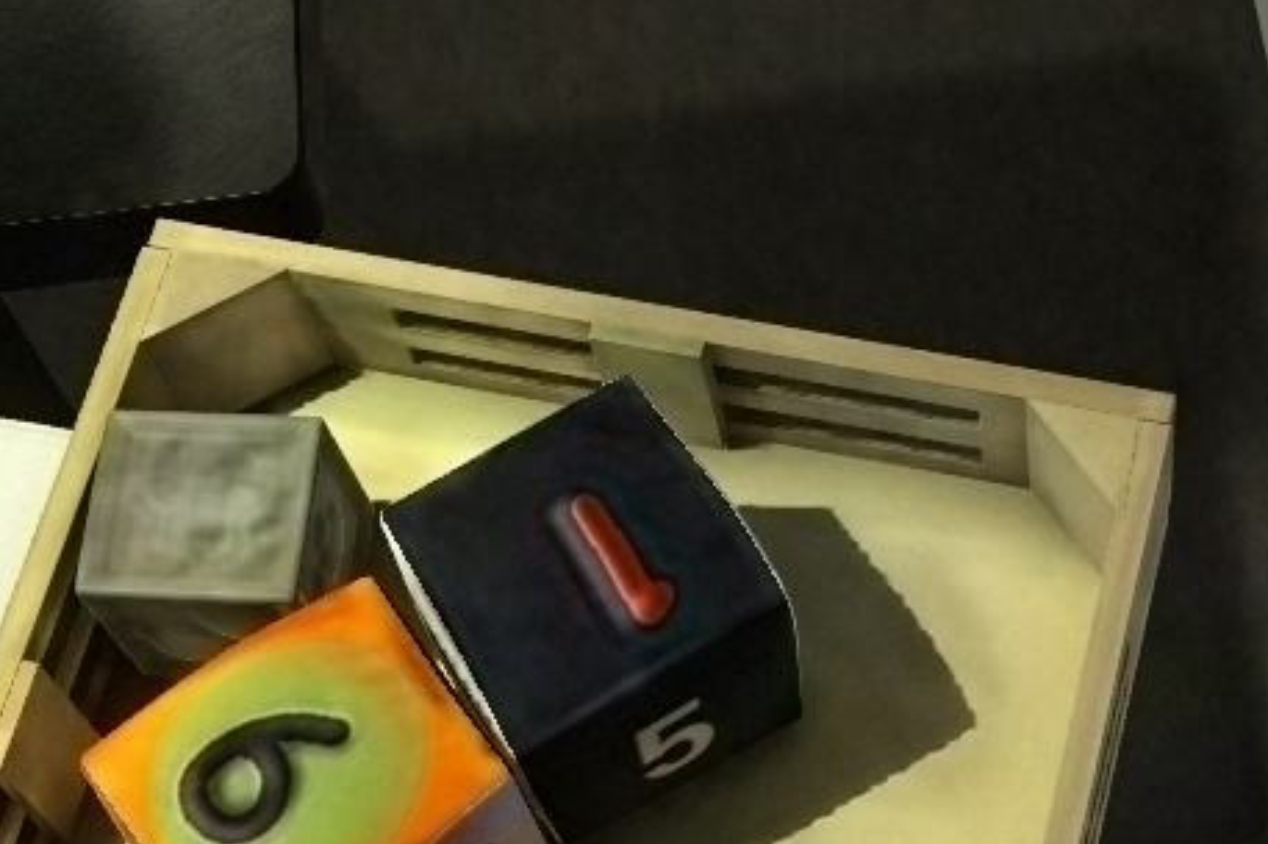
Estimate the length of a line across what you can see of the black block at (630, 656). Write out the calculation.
Real size ≈ 10.2 cm
Endpoints: (508, 438), (698, 777)
Size in pixels = √((698 − 508)² + (777 − 438)²) = 389 px
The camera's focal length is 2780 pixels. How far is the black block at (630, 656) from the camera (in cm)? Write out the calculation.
Depth = focal length × real size / size in pixels = 2780 × 10.2 / 389 = 72.9 cm
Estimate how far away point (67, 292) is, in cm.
207.0
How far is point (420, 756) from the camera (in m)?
0.66
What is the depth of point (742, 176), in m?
2.08
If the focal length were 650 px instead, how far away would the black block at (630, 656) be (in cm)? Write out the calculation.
Depth = focal length × real size / size in pixels = 650 × 10.2 / 389 = 17.0 cm
